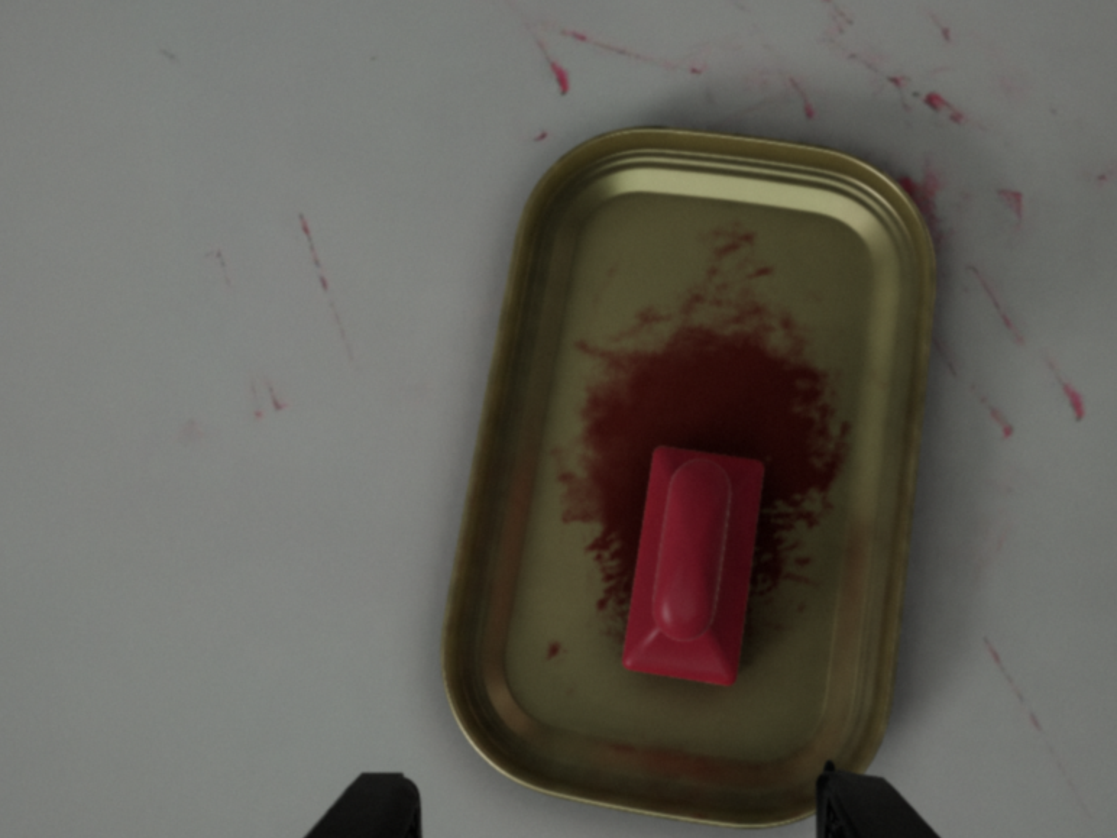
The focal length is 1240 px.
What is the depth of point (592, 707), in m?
0.24
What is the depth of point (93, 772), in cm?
24.7
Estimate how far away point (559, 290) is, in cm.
26.2
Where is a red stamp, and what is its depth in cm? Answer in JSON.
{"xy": [670, 625], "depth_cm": 19.5}
